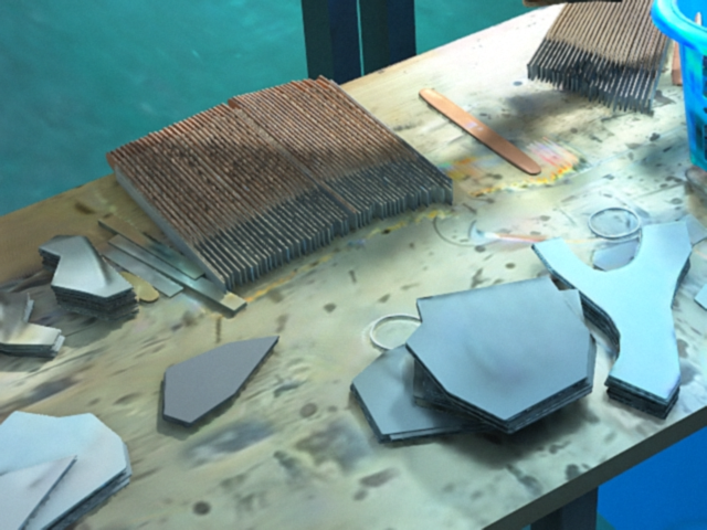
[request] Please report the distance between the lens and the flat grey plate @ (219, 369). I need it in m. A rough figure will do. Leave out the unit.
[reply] 1.3
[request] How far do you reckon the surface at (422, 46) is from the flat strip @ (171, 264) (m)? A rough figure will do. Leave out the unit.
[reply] 2.2
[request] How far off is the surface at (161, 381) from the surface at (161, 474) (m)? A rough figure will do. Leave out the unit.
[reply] 0.1
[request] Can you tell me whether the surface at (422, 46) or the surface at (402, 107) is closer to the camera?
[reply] surface at (402, 107)
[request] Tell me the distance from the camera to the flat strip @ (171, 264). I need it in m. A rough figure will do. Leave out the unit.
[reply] 1.4
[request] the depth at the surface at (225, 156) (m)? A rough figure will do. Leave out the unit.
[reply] 1.5
